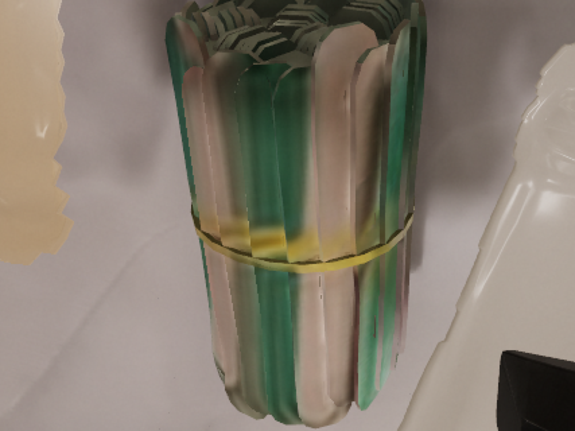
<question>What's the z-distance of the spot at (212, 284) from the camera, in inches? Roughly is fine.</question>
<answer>7 in</answer>
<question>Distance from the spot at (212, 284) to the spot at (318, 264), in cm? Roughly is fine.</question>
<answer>3 cm</answer>
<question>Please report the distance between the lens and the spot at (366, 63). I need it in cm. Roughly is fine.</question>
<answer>15 cm</answer>
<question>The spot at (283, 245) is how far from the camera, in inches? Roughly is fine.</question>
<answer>7 in</answer>
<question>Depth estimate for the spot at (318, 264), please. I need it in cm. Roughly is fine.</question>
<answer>17 cm</answer>
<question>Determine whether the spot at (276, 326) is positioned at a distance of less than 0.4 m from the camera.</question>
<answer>yes</answer>
